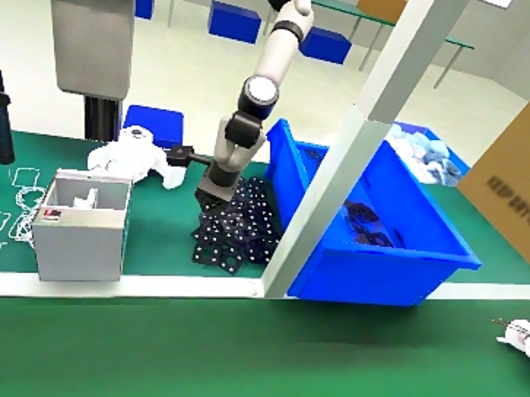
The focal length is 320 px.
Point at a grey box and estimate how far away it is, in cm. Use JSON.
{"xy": [73, 245], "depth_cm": 50.4}
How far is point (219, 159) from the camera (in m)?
0.554
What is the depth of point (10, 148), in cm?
61.6
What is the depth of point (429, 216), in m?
0.715
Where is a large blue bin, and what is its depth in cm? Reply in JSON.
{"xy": [418, 238], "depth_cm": 73.2}
